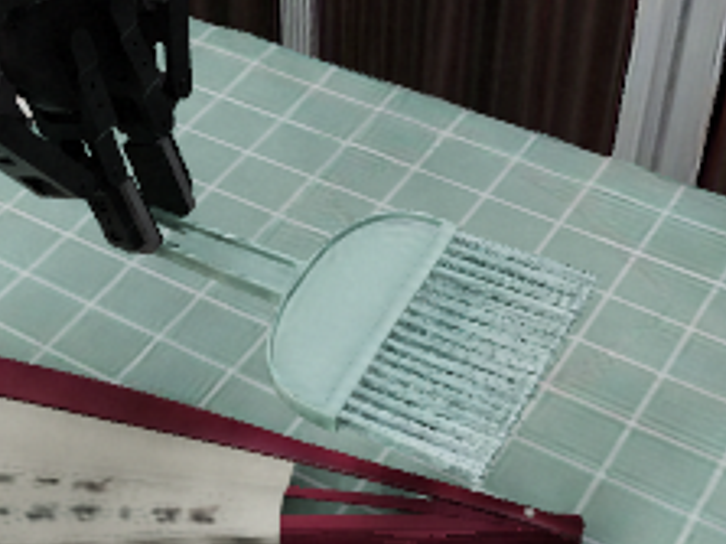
Measured from the camera, the folding hand fan seen at x=89, y=503 is 67.3 centimetres away.
Of point x=304, y=66 and the light green utensil seen at x=346, y=346, the shallower in depth is the light green utensil seen at x=346, y=346.
Of point x=639, y=327 and point x=561, y=539, the one farther from the camera is point x=639, y=327.
Of point x=343, y=99 and point x=109, y=219, the one farther from the camera is point x=343, y=99.
The distance from the camera to point x=561, y=105 is 107.2 centimetres.
Judging by eye, point x=581, y=239 is 84.3 centimetres from the camera.
Between the folding hand fan seen at x=89, y=503 and the light green utensil seen at x=346, y=346, the distance is 16.8 centimetres.
